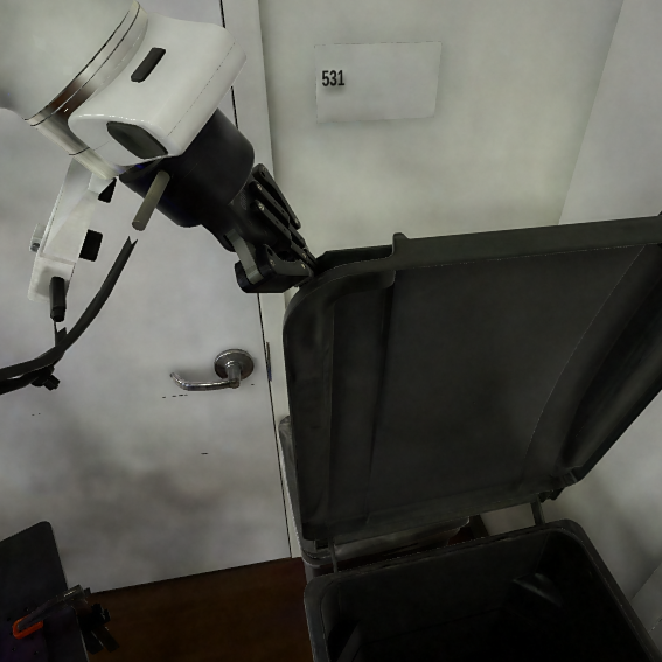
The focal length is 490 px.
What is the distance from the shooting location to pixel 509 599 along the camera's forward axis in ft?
3.101

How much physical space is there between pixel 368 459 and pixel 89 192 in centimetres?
49.8

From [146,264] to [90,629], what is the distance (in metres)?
0.642

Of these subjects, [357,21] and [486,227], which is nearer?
[357,21]

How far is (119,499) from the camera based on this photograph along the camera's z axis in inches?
52.71

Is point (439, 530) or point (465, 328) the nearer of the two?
point (465, 328)

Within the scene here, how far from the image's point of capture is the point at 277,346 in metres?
1.106

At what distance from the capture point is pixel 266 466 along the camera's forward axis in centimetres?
135.9

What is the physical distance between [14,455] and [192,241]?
71.1 cm

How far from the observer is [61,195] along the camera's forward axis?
31.0 cm

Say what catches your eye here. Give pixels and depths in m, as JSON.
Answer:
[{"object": "black bin", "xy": [462, 411], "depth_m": 0.607}]

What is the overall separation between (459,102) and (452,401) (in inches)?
21.92

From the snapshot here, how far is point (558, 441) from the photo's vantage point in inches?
29.44

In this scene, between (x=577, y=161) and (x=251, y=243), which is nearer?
(x=251, y=243)

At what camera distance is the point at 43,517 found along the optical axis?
1.333 metres

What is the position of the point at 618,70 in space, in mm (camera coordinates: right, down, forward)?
(489, -443, 823)

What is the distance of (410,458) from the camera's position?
67.0 cm

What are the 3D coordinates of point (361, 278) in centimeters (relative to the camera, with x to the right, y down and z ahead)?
(2.4, -4.2, 39.2)
